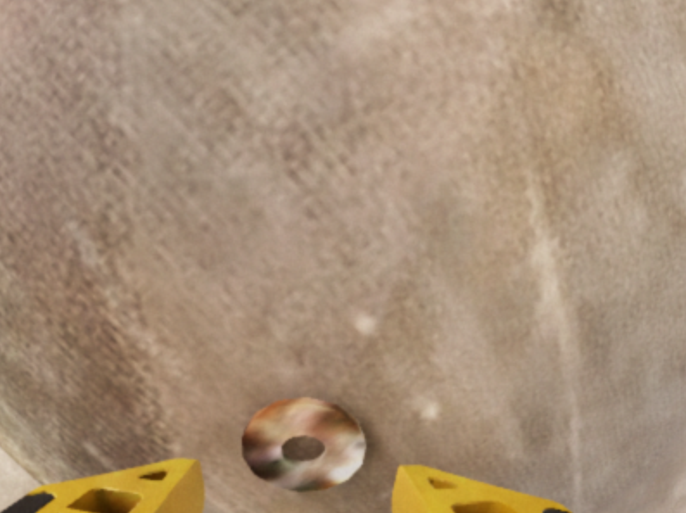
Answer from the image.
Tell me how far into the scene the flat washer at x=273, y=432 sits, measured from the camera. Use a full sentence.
In this image, the depth of the flat washer at x=273, y=432 is roughly 9.0 cm.

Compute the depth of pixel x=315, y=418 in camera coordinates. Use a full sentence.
Along the camera's viewing axis, pixel x=315, y=418 is 8.9 cm out.

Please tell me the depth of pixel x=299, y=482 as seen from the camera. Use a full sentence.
In camera coordinates, pixel x=299, y=482 has a depth of 9.6 cm.

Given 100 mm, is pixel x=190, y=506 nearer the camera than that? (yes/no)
yes

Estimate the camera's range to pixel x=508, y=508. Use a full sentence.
From where the picture was taken, pixel x=508, y=508 is about 6.3 cm away.

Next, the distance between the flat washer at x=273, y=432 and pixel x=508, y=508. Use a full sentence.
Going straight from the flat washer at x=273, y=432 to pixel x=508, y=508 covers 5.4 cm.

